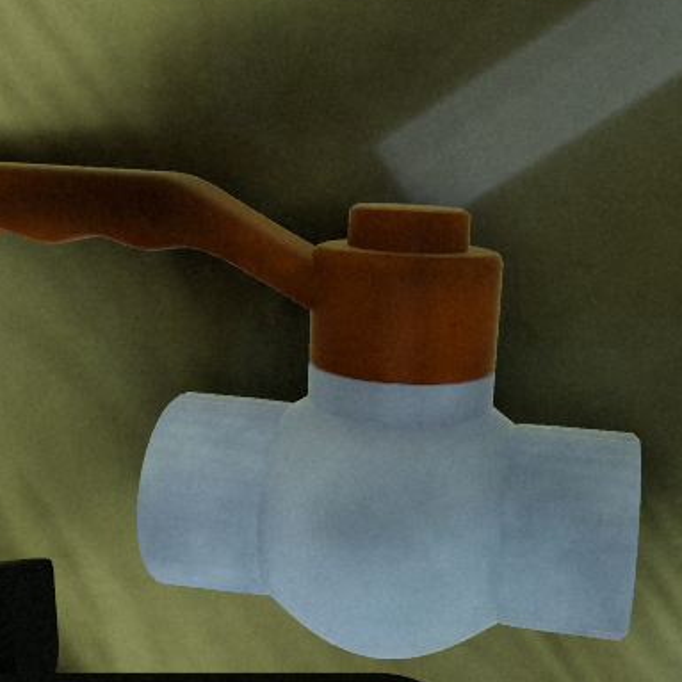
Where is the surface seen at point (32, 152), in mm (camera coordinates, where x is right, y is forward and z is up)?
(-50, 174, 30)

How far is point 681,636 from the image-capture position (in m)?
0.18

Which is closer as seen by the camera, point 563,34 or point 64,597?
point 563,34

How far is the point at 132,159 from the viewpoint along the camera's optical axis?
0.562ft

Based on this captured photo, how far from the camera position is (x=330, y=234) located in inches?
6.66

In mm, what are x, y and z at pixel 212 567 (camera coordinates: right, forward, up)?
(-18, 155, -32)

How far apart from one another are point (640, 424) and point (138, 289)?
0.09 m

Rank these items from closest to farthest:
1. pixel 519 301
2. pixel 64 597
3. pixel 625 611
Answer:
1. pixel 625 611
2. pixel 519 301
3. pixel 64 597

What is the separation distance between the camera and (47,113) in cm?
17.1

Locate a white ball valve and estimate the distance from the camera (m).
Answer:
(367, 563), 0.140 m

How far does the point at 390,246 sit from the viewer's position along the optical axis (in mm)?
145

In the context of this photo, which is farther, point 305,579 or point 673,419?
point 673,419

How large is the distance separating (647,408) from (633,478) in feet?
0.10

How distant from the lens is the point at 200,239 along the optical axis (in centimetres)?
15.2

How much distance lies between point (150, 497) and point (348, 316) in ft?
0.13

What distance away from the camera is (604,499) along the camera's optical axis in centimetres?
14.1

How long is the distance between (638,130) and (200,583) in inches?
3.65

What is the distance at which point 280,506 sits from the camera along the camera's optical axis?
0.15 metres
